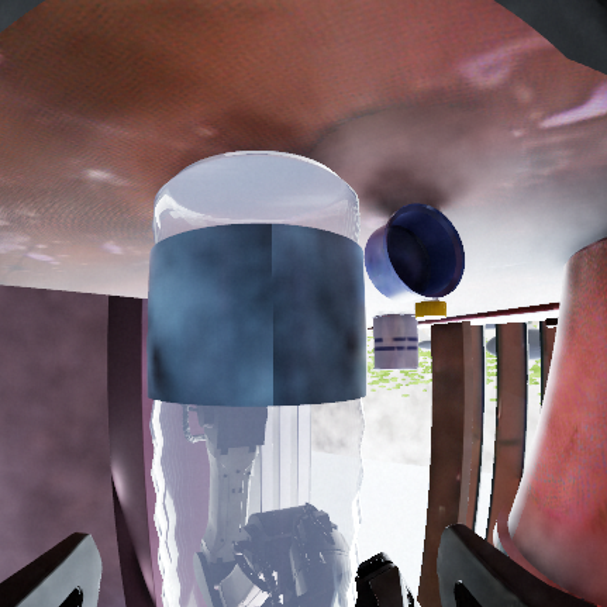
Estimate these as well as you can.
Q: Are my finger tips less than 74 mm off from the water bottle near (216,334)? Answer yes or no.
A: Yes
Q: Please estimate how far the blue striped white can near (397,327) lies ahead of the gripper tips along its pointing axis. Answer in mm.
A: 347 mm
Q: With respect to the TCP, which is closer, the long thin rod near (473,316) or the spot at (479,96)?
A: The spot at (479,96)
Q: Project the fingertip-to-spot at (586,245) vector onto the approach axis: how long is it, in mm?
A: 92 mm
Q: From what the wrist cam shows, up or down to be dead-on the spot at (586,245)?
A: Up
Q: how far sideways is the blue striped white can near (397,327) from the tool tip
Answer in mm.
A: Right 150 mm
